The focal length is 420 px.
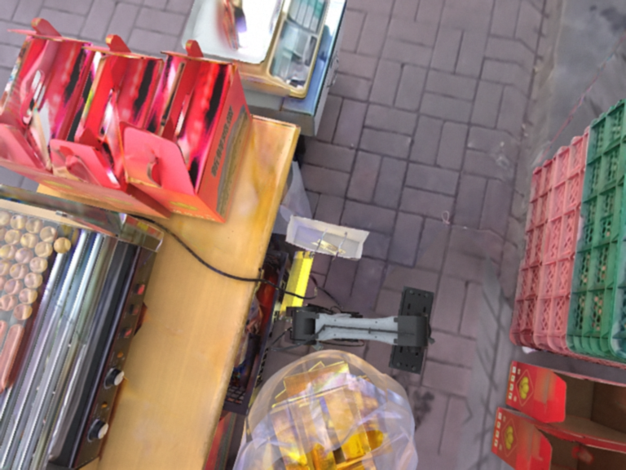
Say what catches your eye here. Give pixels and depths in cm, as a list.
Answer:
- clear plastic bag (306, 395): 105.7 cm
- red gift box (117, 90): 81.4 cm
- open red cardboard box (603, 405): 131.3 cm

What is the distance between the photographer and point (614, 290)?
907mm

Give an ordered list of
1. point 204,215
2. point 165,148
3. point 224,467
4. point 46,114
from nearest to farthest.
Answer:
1. point 165,148
2. point 46,114
3. point 204,215
4. point 224,467

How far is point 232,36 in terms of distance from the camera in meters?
1.135

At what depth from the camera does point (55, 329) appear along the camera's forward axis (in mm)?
806

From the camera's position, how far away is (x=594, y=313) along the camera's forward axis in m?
0.980

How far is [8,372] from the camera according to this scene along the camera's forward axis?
773 millimetres

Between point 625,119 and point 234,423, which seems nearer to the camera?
point 625,119

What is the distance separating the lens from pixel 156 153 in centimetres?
74.2

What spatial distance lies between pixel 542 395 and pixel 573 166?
0.665m

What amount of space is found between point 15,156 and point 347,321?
2.476ft

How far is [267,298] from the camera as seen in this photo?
123.7cm

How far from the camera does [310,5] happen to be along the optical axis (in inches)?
47.14

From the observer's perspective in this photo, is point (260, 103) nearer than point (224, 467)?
Yes

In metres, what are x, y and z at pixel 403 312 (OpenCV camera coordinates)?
(0.231, 0.198, 1.073)

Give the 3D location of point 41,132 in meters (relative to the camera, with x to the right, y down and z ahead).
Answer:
(-0.524, -0.197, 0.807)

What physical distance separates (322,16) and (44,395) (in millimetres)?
1156

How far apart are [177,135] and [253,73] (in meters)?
0.421
